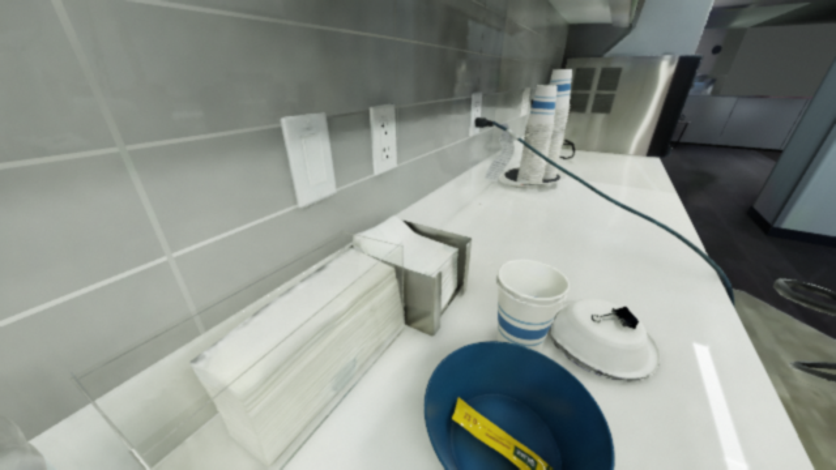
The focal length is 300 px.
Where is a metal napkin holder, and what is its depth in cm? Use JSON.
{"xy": [429, 294], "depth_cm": 43.4}
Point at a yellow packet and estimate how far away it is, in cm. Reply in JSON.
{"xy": [516, 449], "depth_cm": 31.3}
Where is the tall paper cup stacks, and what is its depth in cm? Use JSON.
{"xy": [538, 124], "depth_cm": 97.6}
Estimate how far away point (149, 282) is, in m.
0.282
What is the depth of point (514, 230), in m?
0.795
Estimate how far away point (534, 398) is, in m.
0.359
